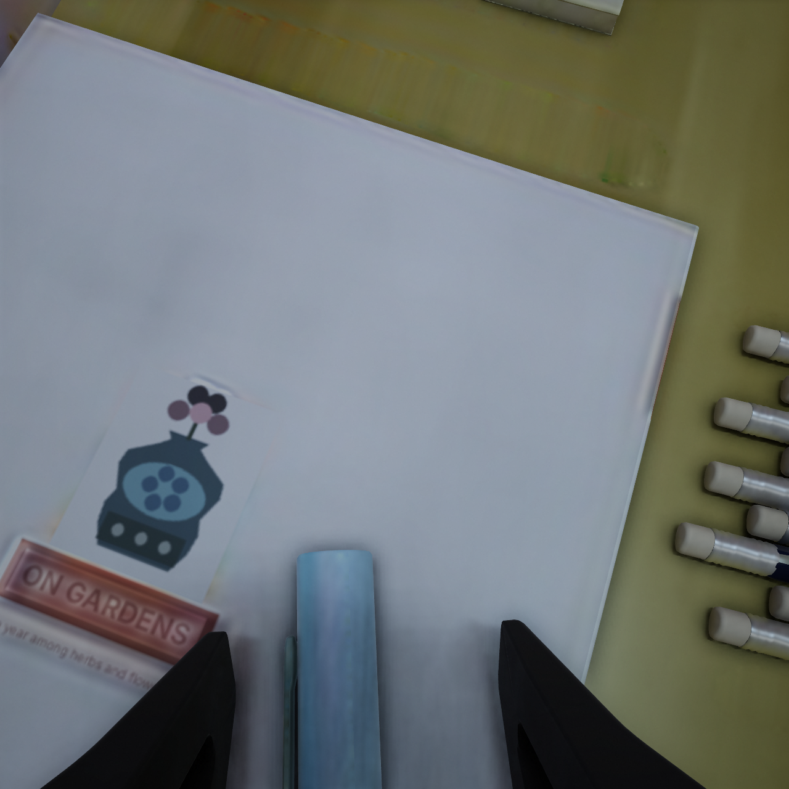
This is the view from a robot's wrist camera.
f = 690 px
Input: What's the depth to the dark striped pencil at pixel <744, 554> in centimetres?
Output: ~14.1 centimetres
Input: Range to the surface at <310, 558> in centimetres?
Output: ~12.0 centimetres
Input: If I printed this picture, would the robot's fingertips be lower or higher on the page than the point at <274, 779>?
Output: higher
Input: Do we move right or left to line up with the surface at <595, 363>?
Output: right
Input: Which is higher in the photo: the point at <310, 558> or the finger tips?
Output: the point at <310, 558>
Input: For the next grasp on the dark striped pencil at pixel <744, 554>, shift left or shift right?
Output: right
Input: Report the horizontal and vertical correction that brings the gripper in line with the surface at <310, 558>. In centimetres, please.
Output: left 1.0 centimetres, then up 0.8 centimetres
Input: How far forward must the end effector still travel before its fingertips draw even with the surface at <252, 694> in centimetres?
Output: ~0.9 centimetres
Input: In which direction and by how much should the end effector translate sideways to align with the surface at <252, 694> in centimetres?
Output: left 2.1 centimetres
